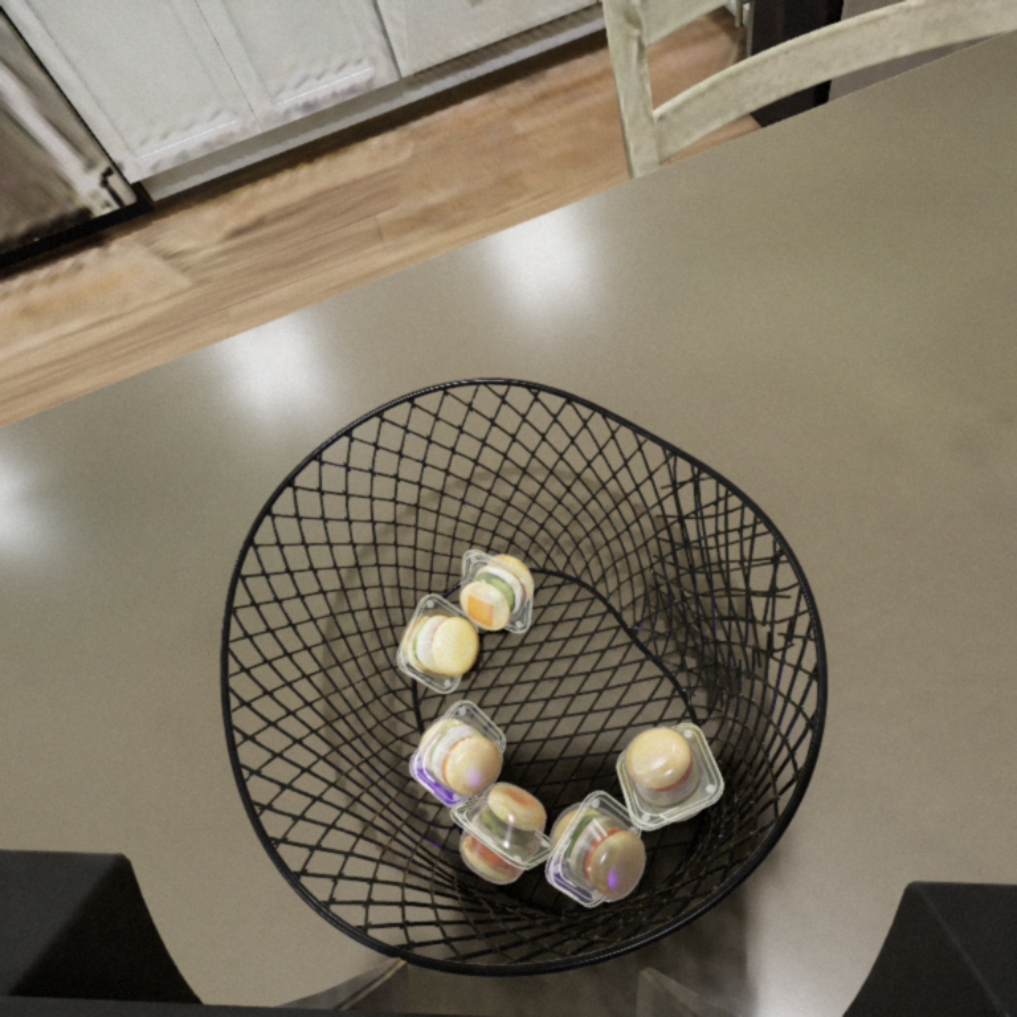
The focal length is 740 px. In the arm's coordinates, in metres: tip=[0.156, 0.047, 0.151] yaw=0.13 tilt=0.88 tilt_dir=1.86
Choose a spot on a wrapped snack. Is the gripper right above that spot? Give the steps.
Wrapped snack: at (489, 589)
Where the gripper would land: (603, 977)
Gap right in the picture: about -0.040 m
Gap up in the picture: about 0.138 m
Picture right, in the arm's axes = (cos(yaw), sin(yaw)) = (cos(0.13), sin(0.13)) = (0.992, 0.130)
Picture up, in the arm's axes = (-sin(yaw), cos(yaw)) = (-0.130, 0.992)
Move = gap right * picture right + gap up * picture up = -0.040 * (0.992, 0.130) + 0.138 * (-0.130, 0.992) = (-0.058, 0.132) m
Target = tip + move = (0.156, 0.047) + (-0.058, 0.132) = (0.098, 0.179) m
Length of the move = sqrt((-0.058)^2 + 0.132^2) = 0.144 m
Lined up (within 0.02 m)? 0.144 >= 0.02, so no
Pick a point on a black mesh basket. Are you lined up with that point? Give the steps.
Black mesh basket: at (396, 951)
Where the gripper would land: (603, 977)
Gap right in the picture: about -0.041 m
Gap up in the picture: about 0.004 m
Picture right, in the arm's axes = (cos(yaw), sin(yaw)) = (cos(0.13), sin(0.13)) = (0.992, 0.130)
Picture up, in the arm's axes = (-sin(yaw), cos(yaw)) = (-0.130, 0.992)
Move = gap right * picture right + gap up * picture up = -0.041 * (0.992, 0.130) + 0.004 * (-0.130, 0.992) = (-0.041, -0.001) m
Target = tip + move = (0.156, 0.047) + (-0.041, -0.001) = (0.115, 0.046) m
Length of the move = sqrt((-0.041)^2 + (-0.001)^2) = 0.041 m
Lined up (within 0.02 m)? 0.041 >= 0.02, so no
